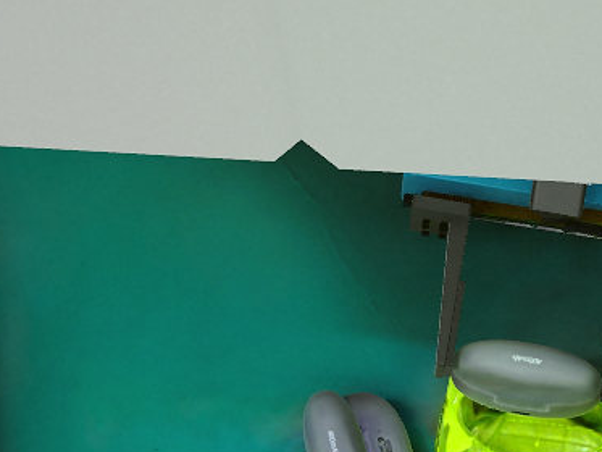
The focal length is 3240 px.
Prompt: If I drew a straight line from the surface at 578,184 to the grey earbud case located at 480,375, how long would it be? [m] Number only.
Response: 0.10

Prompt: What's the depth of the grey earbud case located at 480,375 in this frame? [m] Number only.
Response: 1.47

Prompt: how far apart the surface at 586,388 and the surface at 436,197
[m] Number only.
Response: 0.11

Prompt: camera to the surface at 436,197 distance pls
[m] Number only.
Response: 1.50

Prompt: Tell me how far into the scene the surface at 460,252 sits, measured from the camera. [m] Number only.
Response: 1.49

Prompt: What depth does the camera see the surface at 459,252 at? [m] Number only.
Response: 1.49

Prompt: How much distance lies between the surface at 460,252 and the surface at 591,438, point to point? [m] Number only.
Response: 0.12

